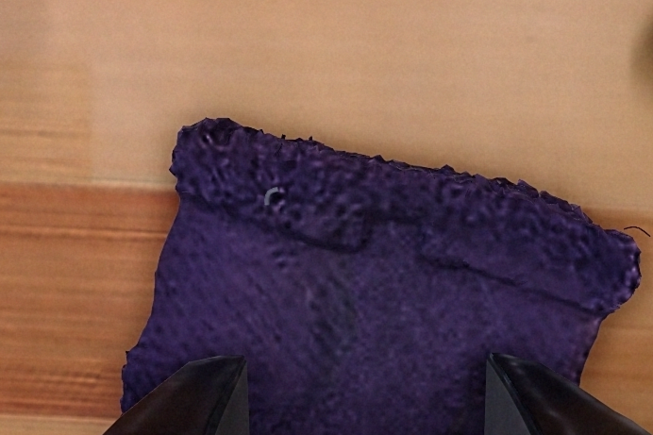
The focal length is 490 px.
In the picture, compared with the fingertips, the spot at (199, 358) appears higher.
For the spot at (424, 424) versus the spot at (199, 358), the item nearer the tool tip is the spot at (424, 424).
